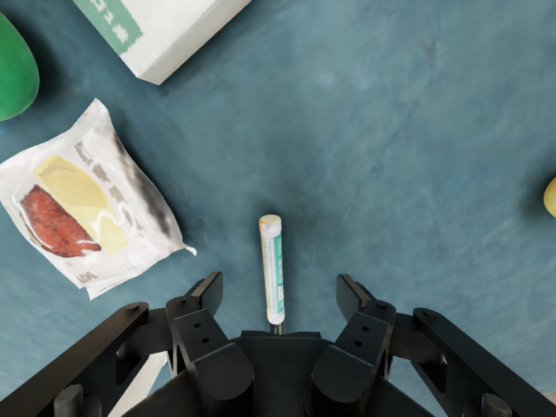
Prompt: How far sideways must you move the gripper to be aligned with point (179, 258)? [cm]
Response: left by 8.3

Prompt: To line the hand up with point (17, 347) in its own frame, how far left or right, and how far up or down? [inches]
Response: left by 10.5, down by 3.6

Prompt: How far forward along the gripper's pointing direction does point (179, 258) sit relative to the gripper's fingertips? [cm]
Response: 1.8

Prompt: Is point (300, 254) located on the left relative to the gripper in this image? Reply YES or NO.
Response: NO.

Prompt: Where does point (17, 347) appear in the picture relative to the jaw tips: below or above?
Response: Below.

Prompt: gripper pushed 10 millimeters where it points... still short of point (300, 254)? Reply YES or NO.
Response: YES.

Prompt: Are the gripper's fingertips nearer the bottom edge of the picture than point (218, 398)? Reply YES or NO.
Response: NO.

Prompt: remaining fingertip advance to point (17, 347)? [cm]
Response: 4.9

